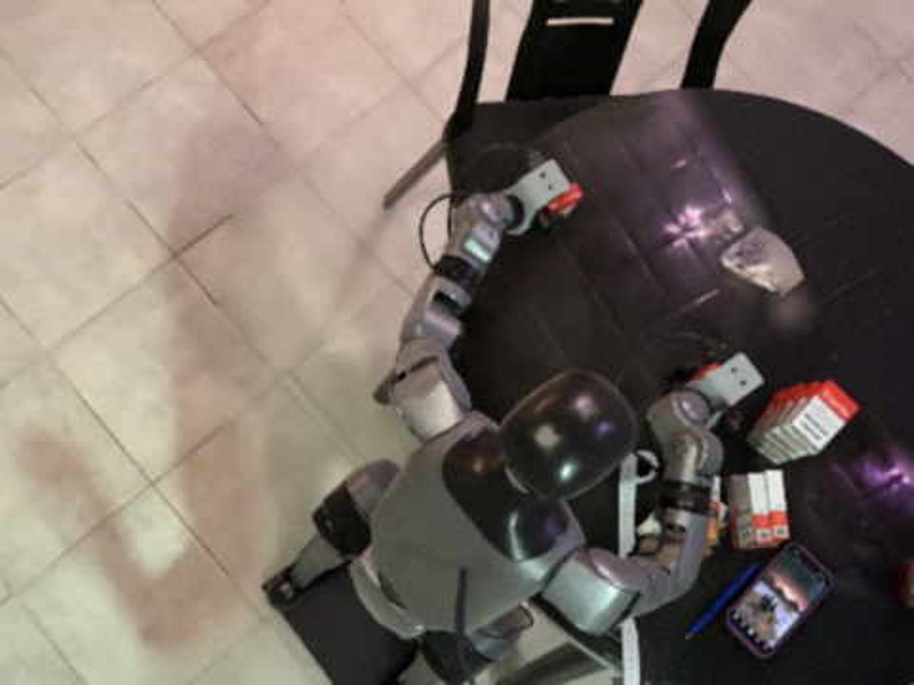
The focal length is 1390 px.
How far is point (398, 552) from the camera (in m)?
1.681
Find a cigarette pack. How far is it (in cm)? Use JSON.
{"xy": [836, 411], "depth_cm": 188.1}
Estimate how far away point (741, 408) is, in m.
1.988
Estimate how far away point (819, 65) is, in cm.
314.7
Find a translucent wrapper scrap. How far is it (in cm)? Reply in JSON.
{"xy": [753, 254], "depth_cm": 205.8}
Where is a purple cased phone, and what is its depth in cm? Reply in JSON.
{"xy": [800, 590], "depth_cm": 190.3}
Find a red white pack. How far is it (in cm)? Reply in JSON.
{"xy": [779, 528], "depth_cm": 183.3}
